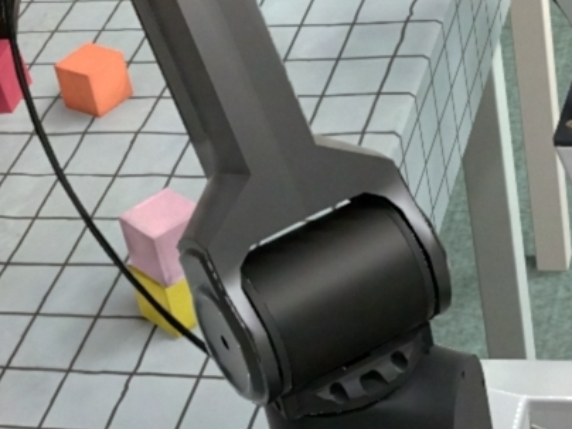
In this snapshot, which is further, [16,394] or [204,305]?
[16,394]

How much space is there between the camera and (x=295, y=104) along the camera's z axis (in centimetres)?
67.7

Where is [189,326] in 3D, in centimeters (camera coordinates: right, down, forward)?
(-5.5, 6.3, 94.8)

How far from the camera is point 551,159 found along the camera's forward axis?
208.0 centimetres

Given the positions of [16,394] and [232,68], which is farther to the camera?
[16,394]

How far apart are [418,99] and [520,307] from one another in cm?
72.8

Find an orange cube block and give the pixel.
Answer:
(88, 85)

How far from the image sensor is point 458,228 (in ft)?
7.526

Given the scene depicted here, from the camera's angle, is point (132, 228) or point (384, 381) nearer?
point (384, 381)

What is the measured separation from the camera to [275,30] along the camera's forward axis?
122.0cm

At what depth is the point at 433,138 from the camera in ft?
3.841

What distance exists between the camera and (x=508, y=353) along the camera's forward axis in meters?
1.854

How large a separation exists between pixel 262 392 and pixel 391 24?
56.6 cm

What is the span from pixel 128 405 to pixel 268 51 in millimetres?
299

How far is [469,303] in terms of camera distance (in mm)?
2159

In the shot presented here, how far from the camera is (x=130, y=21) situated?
126.9cm

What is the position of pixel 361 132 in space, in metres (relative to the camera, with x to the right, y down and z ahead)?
(0.049, -0.053, 1.086)

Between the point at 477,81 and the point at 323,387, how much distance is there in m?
0.658
